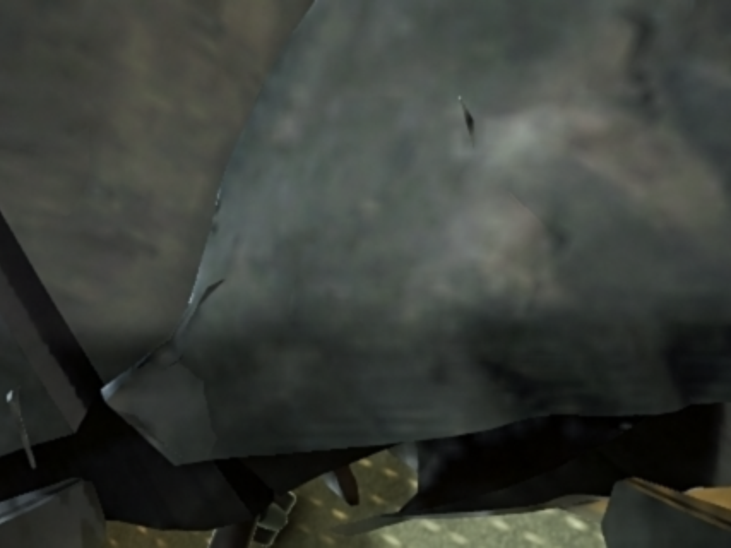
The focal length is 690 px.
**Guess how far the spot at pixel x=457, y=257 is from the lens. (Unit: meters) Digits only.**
0.056

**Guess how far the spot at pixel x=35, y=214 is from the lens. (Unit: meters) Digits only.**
0.073

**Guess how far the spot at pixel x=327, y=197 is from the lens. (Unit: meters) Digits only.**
0.061

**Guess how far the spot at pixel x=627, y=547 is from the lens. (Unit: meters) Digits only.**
0.095

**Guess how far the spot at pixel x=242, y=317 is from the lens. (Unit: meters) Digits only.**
0.068

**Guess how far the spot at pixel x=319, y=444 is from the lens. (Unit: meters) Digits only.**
0.071

